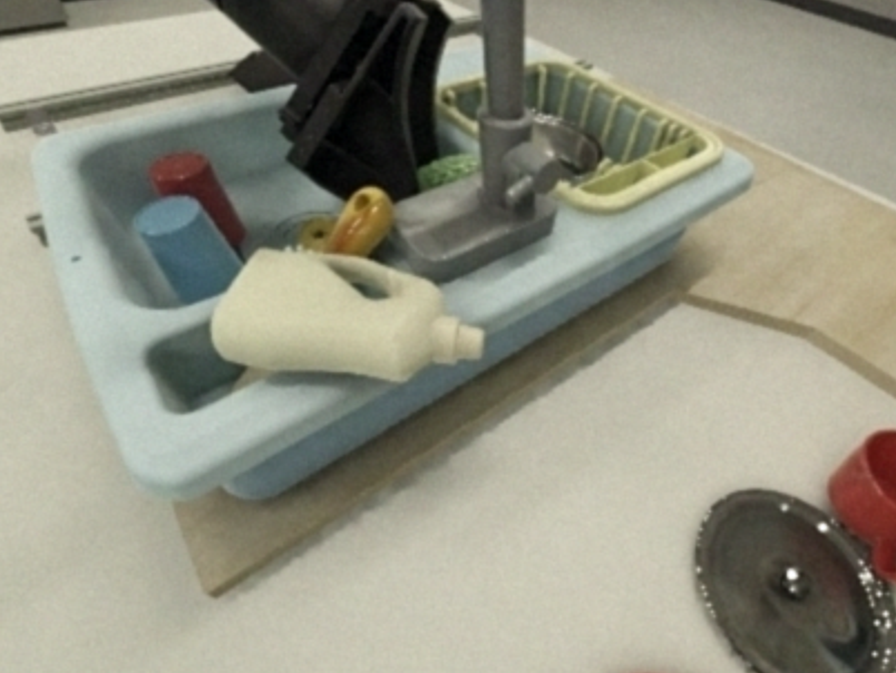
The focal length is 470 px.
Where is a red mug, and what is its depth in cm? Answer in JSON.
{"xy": [894, 491], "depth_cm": 27.6}
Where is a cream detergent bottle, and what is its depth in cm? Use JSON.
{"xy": [268, 322], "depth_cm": 16.9}
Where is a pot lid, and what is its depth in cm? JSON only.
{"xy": [781, 587], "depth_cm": 23.7}
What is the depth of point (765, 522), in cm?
25.9
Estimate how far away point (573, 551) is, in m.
0.245
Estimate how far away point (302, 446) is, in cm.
22.3
